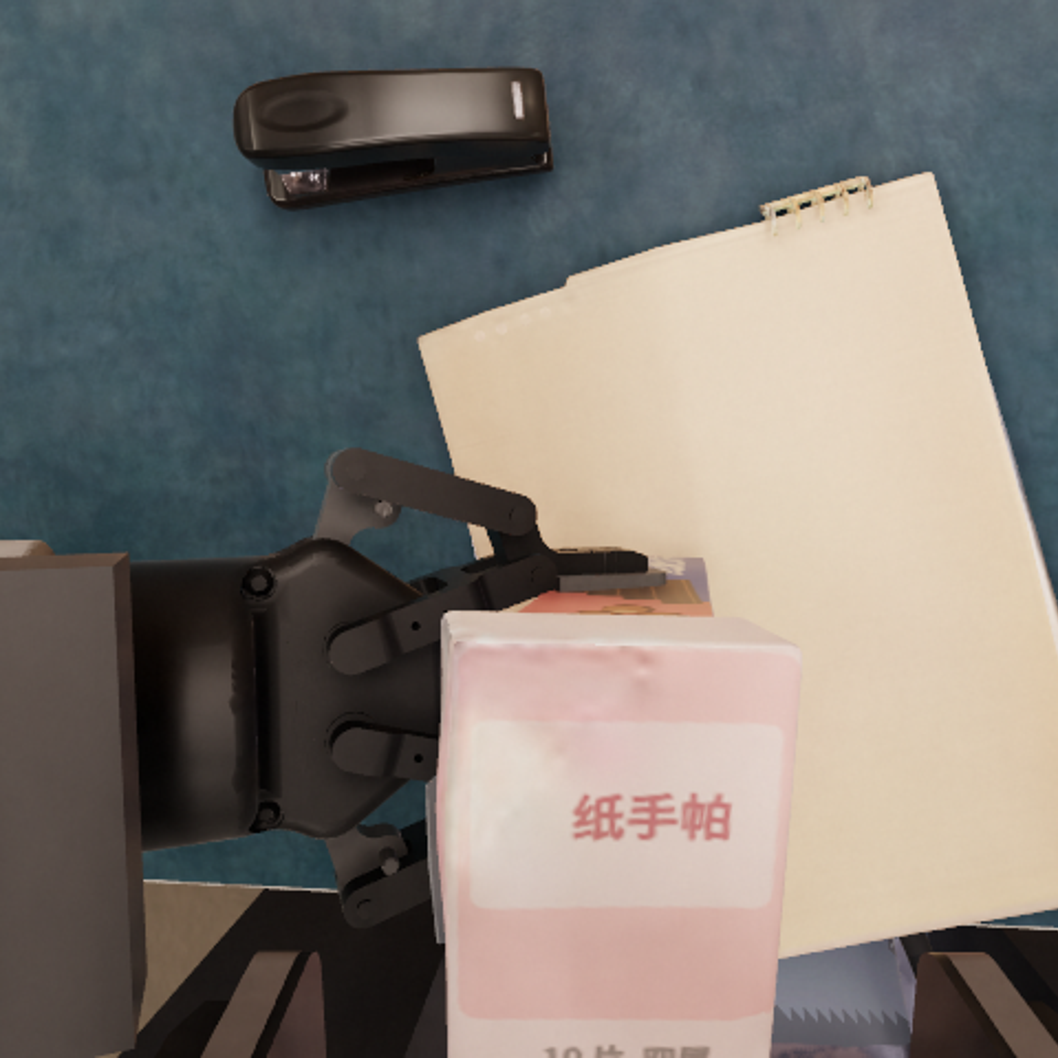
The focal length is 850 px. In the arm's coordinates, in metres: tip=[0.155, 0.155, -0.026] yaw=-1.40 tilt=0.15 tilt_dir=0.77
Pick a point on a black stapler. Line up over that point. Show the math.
Black stapler: pixel (358, 113)
Where the gripper would land: (618, 909)
Gap right in the picture ≈ -0.096 m
Gap up in the picture ≈ 0.195 m
Picture right, in the arm's axes = (cos(yaw), sin(yaw)) = (cos(-1.40), sin(-1.40)) = (0.170, -0.985)
Picture up, in the arm's axes = (-sin(yaw), cos(yaw)) = (0.985, 0.170)
Move = gap right × picture right + gap up × picture up = -0.096 × (0.170, -0.985) + 0.195 × (0.985, 0.170) = (0.176, 0.128) m
Target = tip + move = (0.155, 0.155) + (0.176, 0.128) = (0.331, 0.283) m
Distance to move = √(0.176² + 0.128²) = 0.218 m
Already lined up (within 0.02 m)? 0.218 ≥ 0.02, so no
